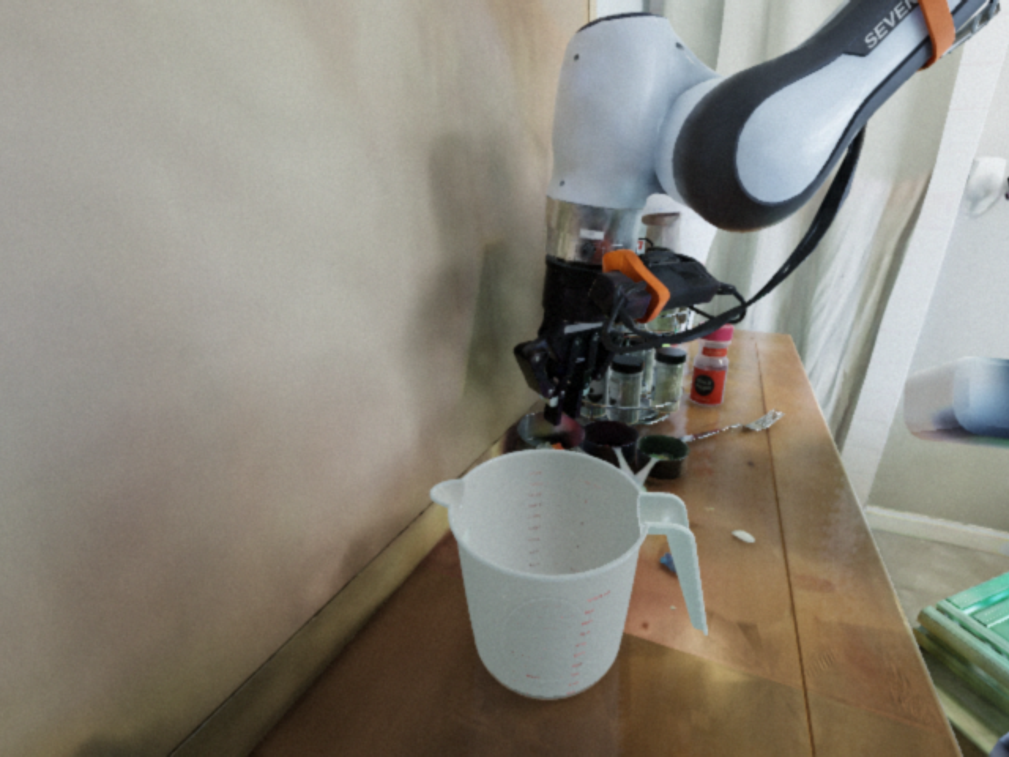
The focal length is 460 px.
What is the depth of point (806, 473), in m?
0.556
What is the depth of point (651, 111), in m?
0.348
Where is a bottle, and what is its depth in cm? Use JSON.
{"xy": [666, 374], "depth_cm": 65.8}
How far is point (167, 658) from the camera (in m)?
0.225
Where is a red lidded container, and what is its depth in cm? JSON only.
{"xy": [708, 354], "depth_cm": 71.4}
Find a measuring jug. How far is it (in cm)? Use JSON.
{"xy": [555, 516], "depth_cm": 37.5}
